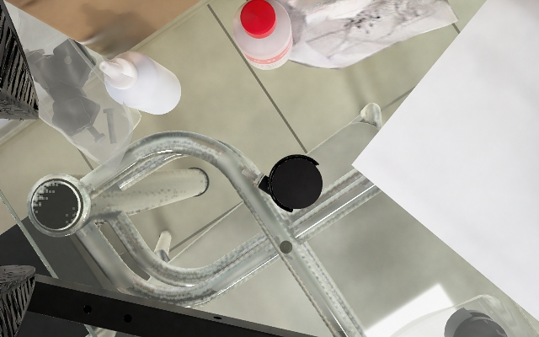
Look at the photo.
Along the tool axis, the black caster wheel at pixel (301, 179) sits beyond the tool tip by 30.5 cm.
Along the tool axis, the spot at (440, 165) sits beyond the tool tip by 34.5 cm.
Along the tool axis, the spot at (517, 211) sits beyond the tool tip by 34.9 cm.
